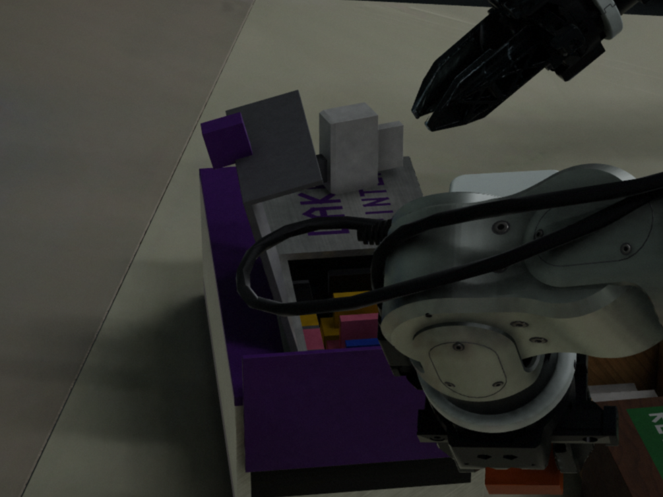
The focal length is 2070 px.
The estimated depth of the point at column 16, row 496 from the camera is 1.031 meters.
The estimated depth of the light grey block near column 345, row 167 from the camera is 1.132 meters.
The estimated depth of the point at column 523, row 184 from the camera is 0.833 meters.
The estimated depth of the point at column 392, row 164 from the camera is 1.151 meters.
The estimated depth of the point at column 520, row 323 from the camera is 0.701 meters.
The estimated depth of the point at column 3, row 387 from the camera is 1.117 meters.
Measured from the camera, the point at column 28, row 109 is 1.423 meters away.
